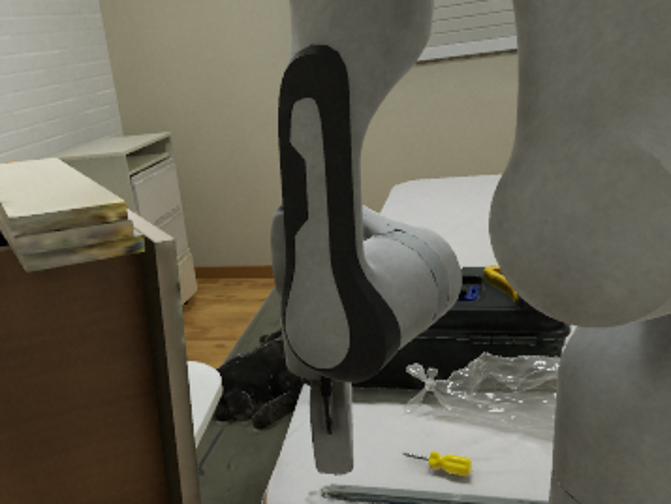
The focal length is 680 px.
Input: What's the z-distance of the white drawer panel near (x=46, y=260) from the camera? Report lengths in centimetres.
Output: 41.1 centimeters
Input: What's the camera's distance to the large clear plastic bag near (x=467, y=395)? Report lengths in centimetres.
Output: 99.3 centimeters
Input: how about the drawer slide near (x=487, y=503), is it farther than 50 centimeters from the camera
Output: yes
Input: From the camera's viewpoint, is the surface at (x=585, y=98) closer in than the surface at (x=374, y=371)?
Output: yes
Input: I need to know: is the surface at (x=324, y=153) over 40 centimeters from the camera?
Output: yes
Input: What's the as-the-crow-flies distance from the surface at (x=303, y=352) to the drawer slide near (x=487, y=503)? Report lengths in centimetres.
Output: 38.5 centimeters
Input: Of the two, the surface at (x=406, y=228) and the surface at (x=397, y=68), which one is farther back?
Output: the surface at (x=406, y=228)
